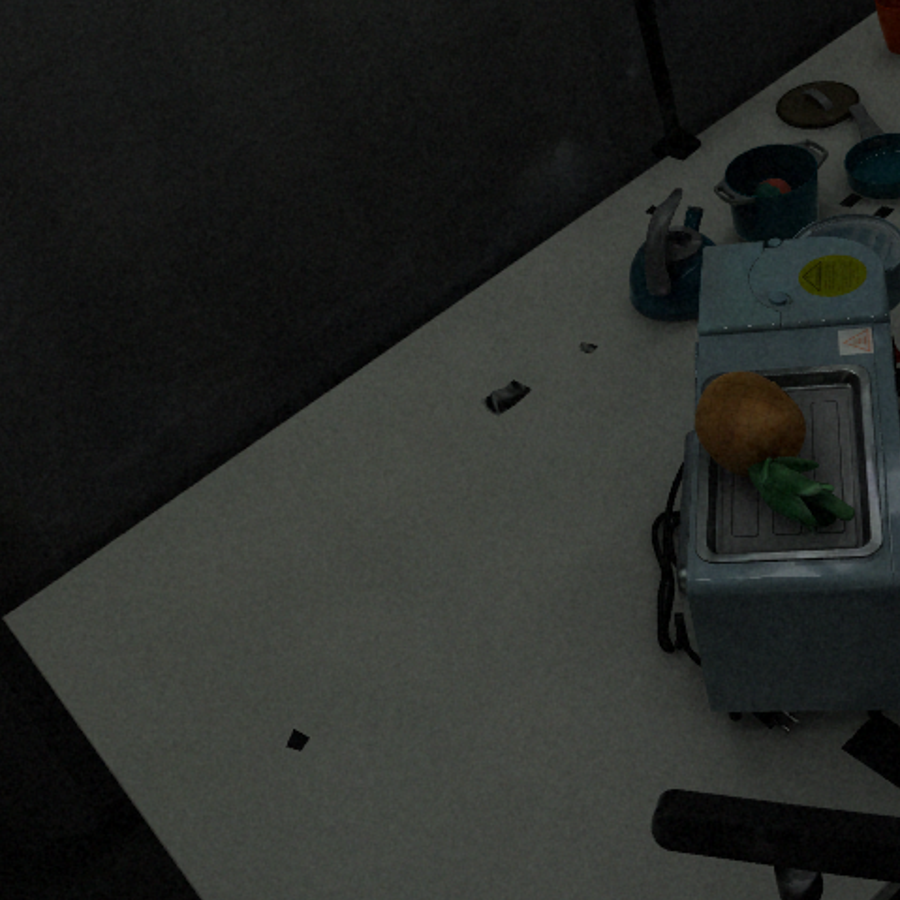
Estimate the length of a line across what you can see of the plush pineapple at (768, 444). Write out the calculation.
True size ~ 16.1 cm
Endpoints: (709, 385), (844, 520)
Size in pixels = sqrt((844 - 709)**2 + (520 - 385)**2) = 191 px
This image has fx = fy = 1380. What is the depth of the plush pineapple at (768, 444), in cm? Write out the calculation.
Depth = focal length * true size / size in pixels = 1380 * 16.1 / 191 = 116.3 cm
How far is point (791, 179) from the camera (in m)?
1.767
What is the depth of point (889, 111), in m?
1.872
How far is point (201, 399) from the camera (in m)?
1.967
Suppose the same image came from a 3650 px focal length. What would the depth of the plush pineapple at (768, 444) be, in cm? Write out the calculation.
Depth = focal length * true size / size in pixels = 3650 * 16.1 / 191 = 307.7 cm
